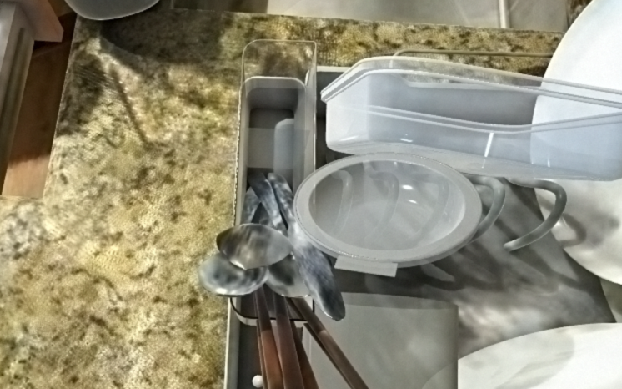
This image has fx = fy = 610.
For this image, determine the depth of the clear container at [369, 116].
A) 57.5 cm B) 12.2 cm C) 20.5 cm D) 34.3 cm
D)
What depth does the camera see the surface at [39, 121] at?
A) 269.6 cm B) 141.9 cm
B)
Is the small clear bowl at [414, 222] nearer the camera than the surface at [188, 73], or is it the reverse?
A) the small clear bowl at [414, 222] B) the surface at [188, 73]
A)
